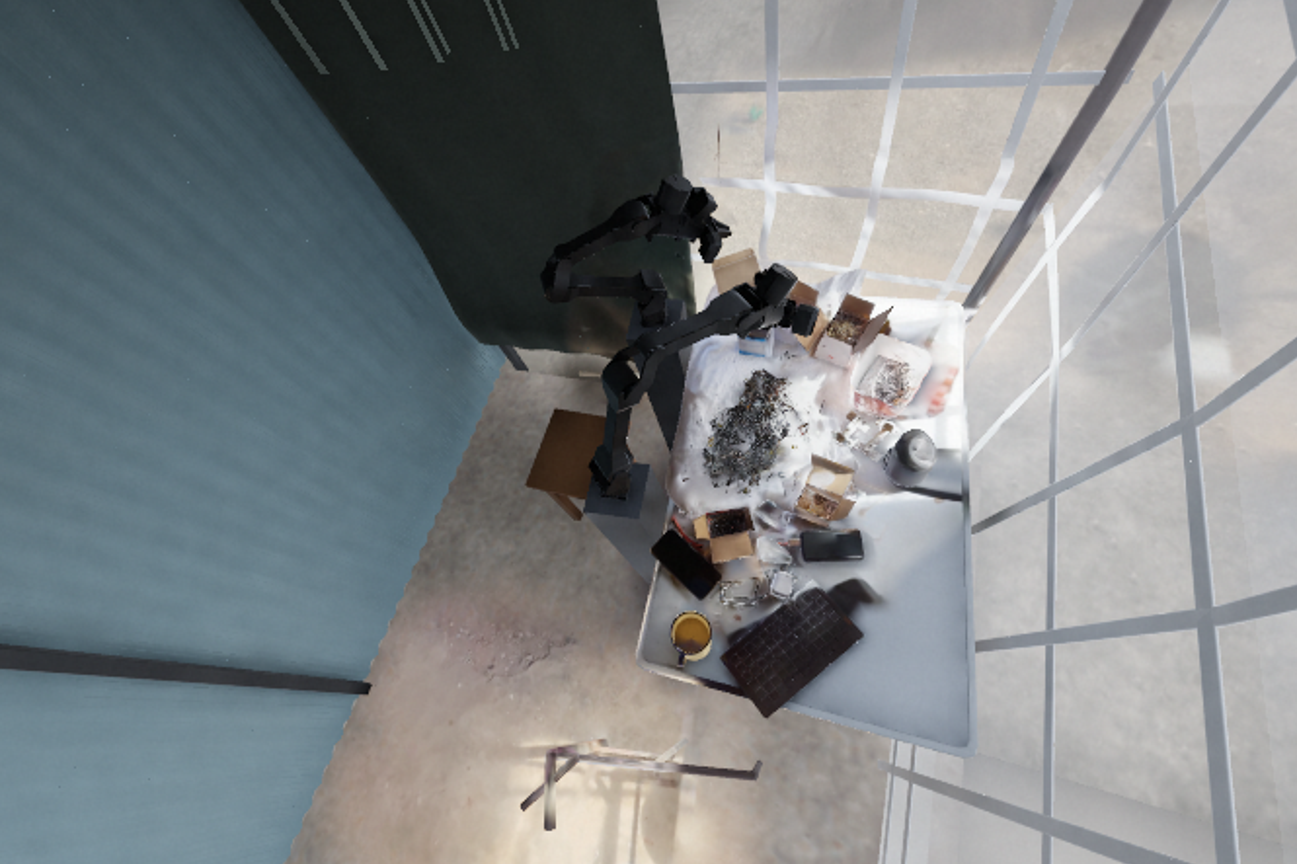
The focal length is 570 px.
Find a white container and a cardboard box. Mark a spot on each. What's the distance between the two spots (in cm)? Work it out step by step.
White container: at (907, 353), depth ≈ 132.9 cm
Cardboard box: at (839, 352), depth ≈ 135.3 cm
Offset in the image plane ≈ 15.0 cm
Depth offset = 135.3 - 132.9 = 2.4 cm
Distance = sqrt(offset in the image plane^2 + depth offset^2) = sqrt(15.0^2 + 2.4^2) = 15.2 cm
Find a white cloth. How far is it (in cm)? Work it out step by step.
Position in the image: (707, 379)
Edge pixels: (685, 388), (838, 395)
Span in pixels = sqrt((838 - 685)^2 + (395 - 388)^2) = 153 px
Real span ≈ 37.0 cm
Depth = focal length * real span / span in pixels = 570 * 37.0 / 153 = 137.8 cm
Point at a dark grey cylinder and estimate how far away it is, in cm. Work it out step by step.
Position in the image: (902, 471)
Edge pixels: (891, 479), (932, 439)
Span in pixels = sqrt((932 - 891)^2 + (479 - 439)^2) = 57 px
Real span ≈ 11.7 cm
Depth = focal length * real span / span in pixels = 570 * 11.7 / 57 = 117.0 cm
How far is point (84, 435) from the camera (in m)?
1.249
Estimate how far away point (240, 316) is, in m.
1.521
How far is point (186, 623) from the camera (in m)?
1.520
